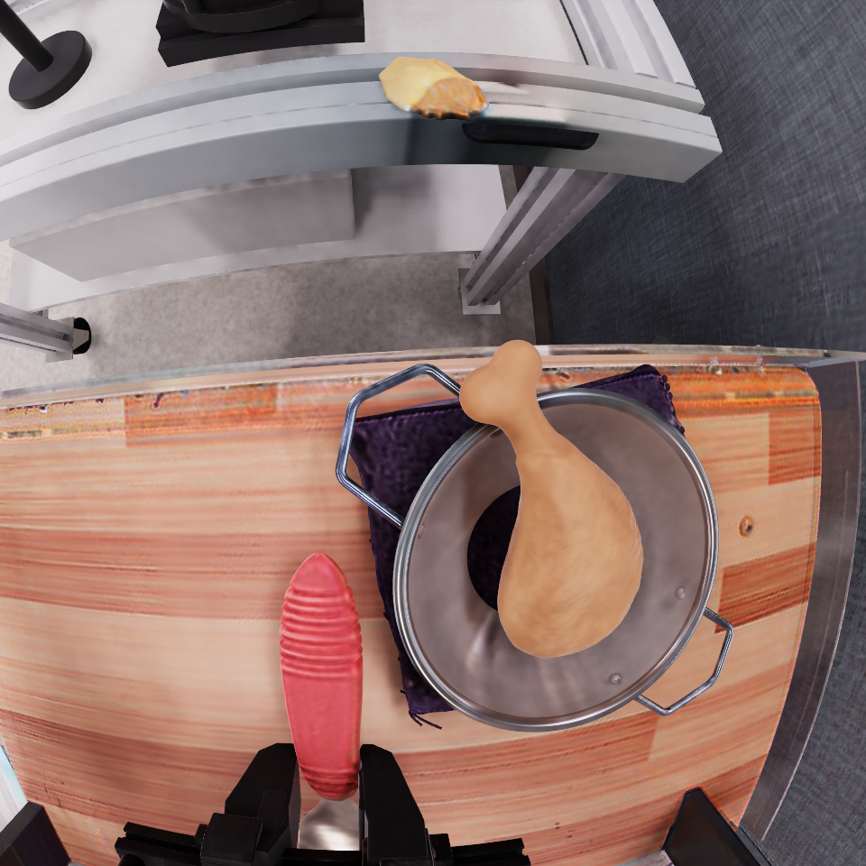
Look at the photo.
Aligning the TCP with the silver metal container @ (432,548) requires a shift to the right.
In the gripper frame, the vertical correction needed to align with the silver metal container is 7.1 cm up.
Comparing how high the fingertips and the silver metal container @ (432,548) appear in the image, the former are lower.
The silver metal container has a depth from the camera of 13.3 cm.
